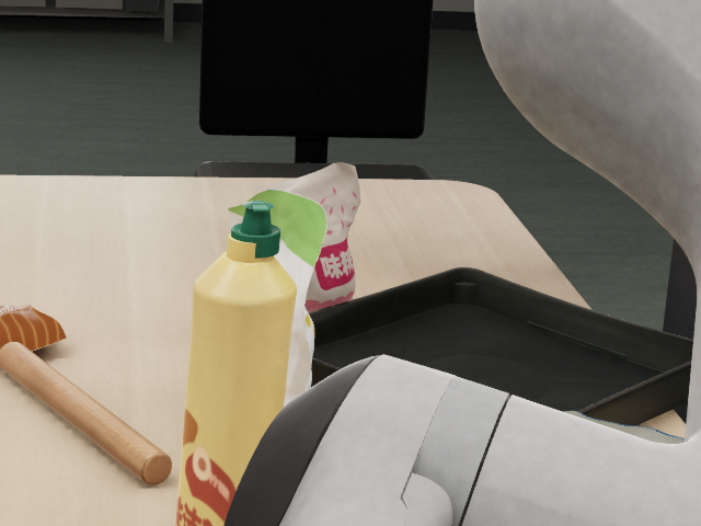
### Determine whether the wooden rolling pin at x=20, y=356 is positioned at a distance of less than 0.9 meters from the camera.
No.

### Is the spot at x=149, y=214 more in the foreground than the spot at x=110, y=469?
No.

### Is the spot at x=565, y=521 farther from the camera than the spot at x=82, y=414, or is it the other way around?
spot at x=82, y=414

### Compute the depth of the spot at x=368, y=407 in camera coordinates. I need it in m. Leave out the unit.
0.50

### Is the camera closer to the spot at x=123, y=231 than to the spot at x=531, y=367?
No.

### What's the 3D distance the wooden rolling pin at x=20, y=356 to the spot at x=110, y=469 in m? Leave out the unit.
0.17

